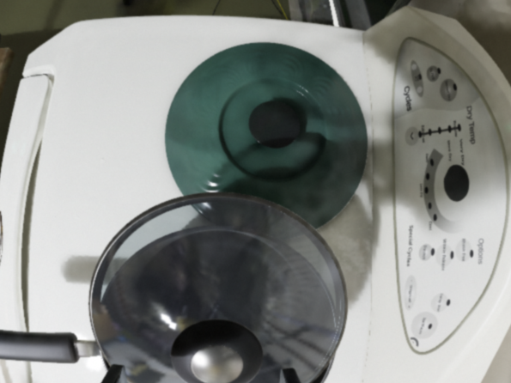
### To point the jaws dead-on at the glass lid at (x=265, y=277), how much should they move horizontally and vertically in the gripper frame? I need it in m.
0.038 to the right; 0.043 up

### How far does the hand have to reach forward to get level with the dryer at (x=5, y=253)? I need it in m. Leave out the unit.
0.227

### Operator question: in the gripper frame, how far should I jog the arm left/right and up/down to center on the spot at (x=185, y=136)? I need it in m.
0.026 to the left; 0.153 up

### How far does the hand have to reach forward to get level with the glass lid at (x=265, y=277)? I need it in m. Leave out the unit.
0.043

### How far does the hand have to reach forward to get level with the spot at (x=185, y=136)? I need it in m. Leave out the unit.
0.195

